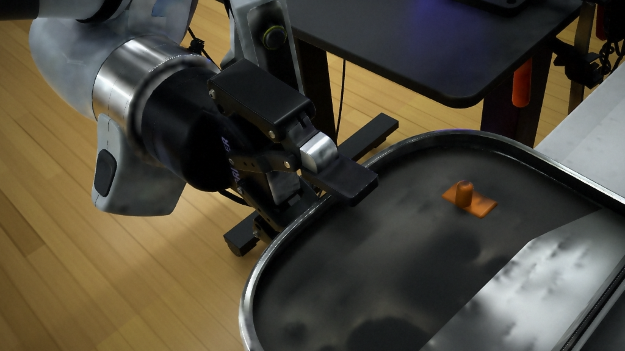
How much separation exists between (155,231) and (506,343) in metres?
1.350

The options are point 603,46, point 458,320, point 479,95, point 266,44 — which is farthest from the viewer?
point 603,46

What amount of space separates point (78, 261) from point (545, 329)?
140.7 centimetres

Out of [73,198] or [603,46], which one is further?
[73,198]

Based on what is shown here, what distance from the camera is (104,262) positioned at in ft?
4.763

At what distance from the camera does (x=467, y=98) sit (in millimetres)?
547

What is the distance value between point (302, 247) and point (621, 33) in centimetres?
70.1

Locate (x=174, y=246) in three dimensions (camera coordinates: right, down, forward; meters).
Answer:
(-0.350, 0.181, 1.461)

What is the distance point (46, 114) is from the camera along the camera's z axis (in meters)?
1.937

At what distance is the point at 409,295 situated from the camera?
0.274m

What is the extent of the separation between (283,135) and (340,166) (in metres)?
0.034

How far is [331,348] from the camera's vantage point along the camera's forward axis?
25.9 centimetres

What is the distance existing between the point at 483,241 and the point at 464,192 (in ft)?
0.088

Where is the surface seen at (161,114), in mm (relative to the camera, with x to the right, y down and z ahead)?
(-97, -39, 369)

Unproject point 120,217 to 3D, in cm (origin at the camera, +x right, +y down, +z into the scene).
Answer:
(-51.9, 11.5, 155.5)

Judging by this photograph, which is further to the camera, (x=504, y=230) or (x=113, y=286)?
(x=113, y=286)

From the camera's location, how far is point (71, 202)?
5.314 ft

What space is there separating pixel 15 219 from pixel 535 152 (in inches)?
63.14

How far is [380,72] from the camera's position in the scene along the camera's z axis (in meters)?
0.603

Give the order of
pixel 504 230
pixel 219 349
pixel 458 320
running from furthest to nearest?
pixel 219 349, pixel 504 230, pixel 458 320

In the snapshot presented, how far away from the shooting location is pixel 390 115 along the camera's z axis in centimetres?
172.2

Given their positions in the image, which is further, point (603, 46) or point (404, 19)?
point (603, 46)

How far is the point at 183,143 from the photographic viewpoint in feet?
1.166
